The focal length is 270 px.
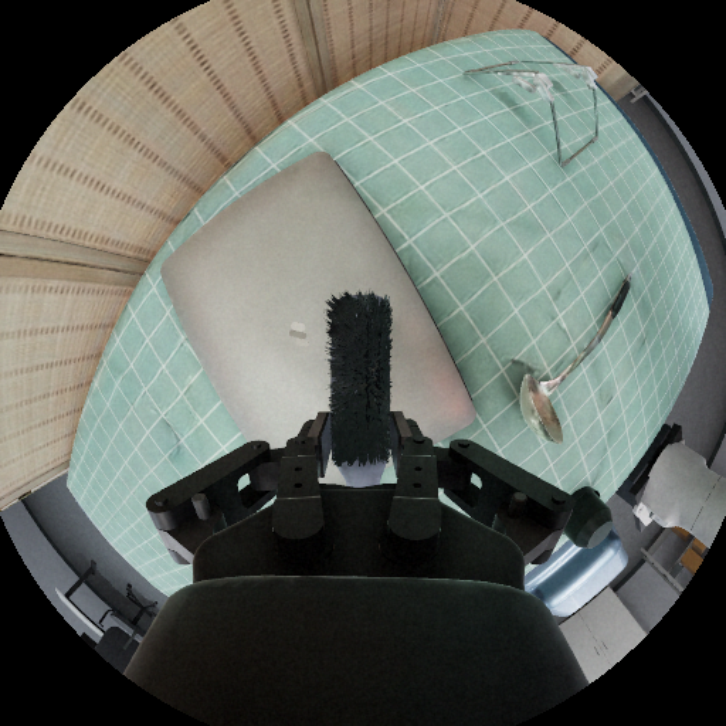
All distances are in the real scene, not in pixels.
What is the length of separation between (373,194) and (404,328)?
0.431 ft

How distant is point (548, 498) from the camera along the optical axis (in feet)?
0.202

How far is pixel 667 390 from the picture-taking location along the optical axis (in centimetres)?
25.0

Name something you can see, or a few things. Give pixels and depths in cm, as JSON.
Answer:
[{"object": "brush", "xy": [362, 468], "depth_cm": 15.5}, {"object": "silver ladle", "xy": [548, 417], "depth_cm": 23.8}]

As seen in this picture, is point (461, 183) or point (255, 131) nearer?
point (461, 183)

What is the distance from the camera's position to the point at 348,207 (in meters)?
0.211

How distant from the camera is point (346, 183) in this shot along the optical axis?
0.208 meters

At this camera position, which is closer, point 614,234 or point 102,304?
point 614,234

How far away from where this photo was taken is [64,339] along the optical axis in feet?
0.752

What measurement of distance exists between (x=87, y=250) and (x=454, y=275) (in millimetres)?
451

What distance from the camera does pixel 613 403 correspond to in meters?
0.253

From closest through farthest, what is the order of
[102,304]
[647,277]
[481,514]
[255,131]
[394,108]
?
[481,514] → [394,108] → [647,277] → [102,304] → [255,131]

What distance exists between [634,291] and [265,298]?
1.509 ft

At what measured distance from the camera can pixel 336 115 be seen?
0.205m

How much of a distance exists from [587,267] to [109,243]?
0.618 meters

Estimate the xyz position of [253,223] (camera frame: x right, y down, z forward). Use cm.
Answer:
(-10.1, -12.9, 21.3)

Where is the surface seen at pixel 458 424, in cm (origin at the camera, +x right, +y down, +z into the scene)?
(9.1, 5.8, 24.1)

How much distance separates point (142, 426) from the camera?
262 millimetres
